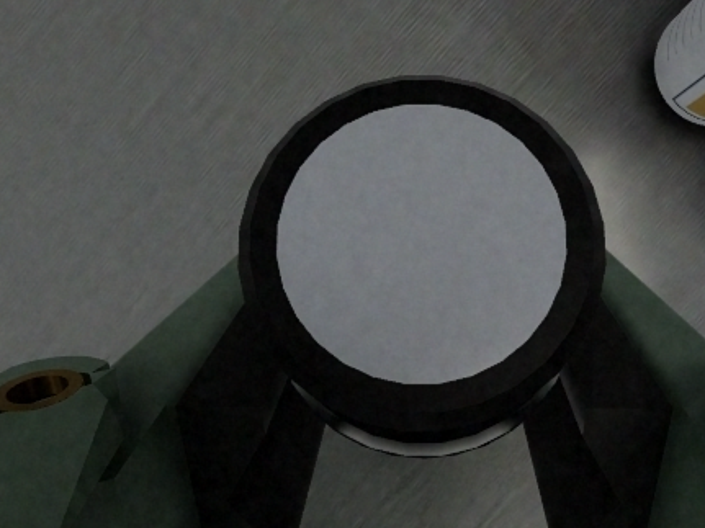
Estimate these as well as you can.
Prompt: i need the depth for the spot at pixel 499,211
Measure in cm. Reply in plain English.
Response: The depth of the spot at pixel 499,211 is 4.5 cm.

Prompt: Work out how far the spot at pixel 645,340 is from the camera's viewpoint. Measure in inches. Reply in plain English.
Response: The distance from the camera to the spot at pixel 645,340 is 2.4 in.

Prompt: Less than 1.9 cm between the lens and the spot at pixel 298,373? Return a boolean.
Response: False

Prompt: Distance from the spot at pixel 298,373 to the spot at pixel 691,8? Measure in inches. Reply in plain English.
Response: Between the spot at pixel 691,8 and the spot at pixel 298,373, the distance is 6.2 in.

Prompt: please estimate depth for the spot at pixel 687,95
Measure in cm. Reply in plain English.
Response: Relative to the camera, the spot at pixel 687,95 sits at a depth of 16.0 cm.

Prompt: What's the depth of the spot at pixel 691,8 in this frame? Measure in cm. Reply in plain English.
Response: The distance between the lens and the spot at pixel 691,8 is 15.3 cm.

